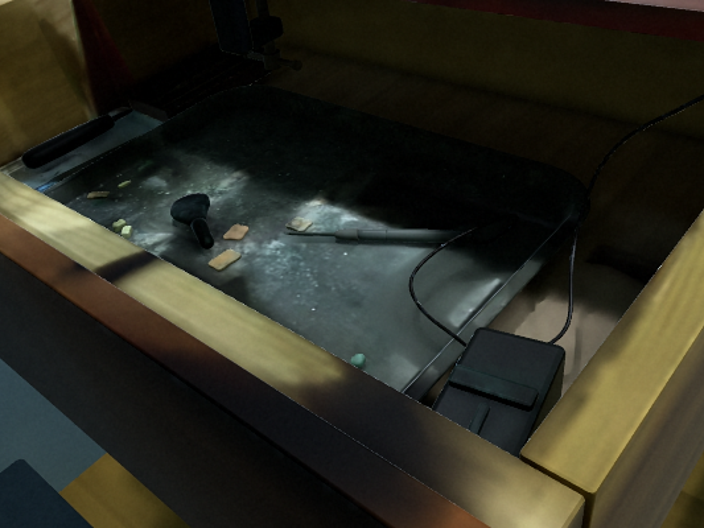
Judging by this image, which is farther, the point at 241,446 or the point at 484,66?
the point at 484,66

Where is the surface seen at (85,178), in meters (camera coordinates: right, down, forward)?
(-0.253, -0.081, 0.659)

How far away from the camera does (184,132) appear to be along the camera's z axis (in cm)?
72.1

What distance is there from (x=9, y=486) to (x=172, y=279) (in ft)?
1.968

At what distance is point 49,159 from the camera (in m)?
0.716

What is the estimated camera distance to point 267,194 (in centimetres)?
61.5

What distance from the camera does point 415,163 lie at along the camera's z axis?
24.47 inches

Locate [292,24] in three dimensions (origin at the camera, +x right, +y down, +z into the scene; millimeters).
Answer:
(-73, -295, 859)

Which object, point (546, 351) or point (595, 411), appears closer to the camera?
point (595, 411)

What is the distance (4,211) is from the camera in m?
0.367

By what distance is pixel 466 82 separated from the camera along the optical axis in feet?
2.400

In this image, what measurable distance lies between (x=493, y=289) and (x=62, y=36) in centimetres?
53.1

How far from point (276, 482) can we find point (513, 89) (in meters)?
0.554

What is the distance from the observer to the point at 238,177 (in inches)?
25.36

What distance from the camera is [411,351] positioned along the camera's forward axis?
451 millimetres

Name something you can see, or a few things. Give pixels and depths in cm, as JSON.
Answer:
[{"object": "black bench vice", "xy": [229, 34], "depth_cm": 56.6}]

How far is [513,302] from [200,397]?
0.290m

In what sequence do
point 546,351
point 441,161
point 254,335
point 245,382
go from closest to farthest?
point 245,382 → point 254,335 → point 546,351 → point 441,161
